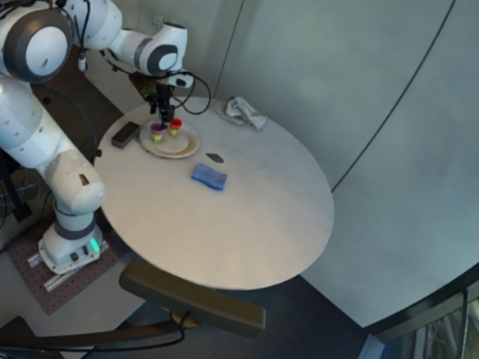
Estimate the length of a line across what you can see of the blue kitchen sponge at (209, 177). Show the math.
Physical size ~ 10.8 cm
Edge pixels: (194, 171), (224, 183)
Size in pixels = sqrt((224 - 194)**2 + (183 - 171)**2) = 32 px
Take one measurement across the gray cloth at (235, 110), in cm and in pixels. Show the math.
Physical size ~ 22.1 cm
Edge pixels: (221, 100), (259, 128)
Size in pixels = sqrt((259 - 221)**2 + (128 - 100)**2) = 47 px
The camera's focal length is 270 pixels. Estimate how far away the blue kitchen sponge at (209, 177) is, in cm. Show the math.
Distance = focal length * physical size / size in pixels = 270 * 10.8 / 32 = 91.1 cm
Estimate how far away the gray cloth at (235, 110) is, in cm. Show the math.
Distance = focal length * physical size / size in pixels = 270 * 22.1 / 47 = 127.0 cm
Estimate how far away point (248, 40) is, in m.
1.42
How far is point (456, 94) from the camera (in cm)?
79.3
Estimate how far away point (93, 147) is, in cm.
231.1
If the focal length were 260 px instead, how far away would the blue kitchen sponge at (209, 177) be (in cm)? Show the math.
Distance = focal length * physical size / size in pixels = 260 * 10.8 / 32 = 87.8 cm
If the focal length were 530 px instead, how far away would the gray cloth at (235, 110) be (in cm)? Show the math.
Distance = focal length * physical size / size in pixels = 530 * 22.1 / 47 = 249.2 cm
